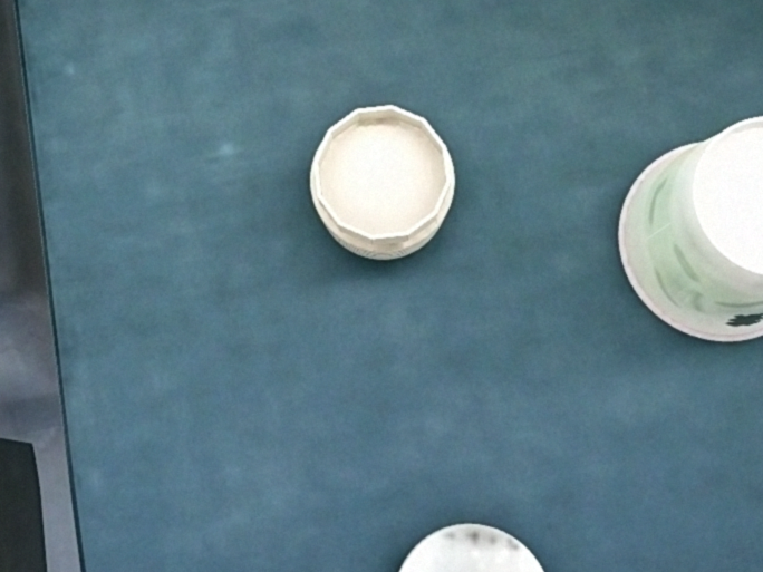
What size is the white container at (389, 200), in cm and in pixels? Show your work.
True size: about 5.2 cm
Edges: (338, 122), (427, 241)
Apparent size = sqrt((427 - 338)^2 + (241 - 122)^2) = 149 px
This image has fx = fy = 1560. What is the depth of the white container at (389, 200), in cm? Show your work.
Depth = focal length * true size / apparent size = 1560 * 5.2 / 149 = 54.4 cm
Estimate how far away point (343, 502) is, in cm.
55.5
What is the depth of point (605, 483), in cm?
55.1
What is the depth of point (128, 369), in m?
0.572
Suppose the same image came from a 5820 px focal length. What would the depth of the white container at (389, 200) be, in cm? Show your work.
Depth = focal length * true size / apparent size = 5820 * 5.2 / 149 = 203.1 cm
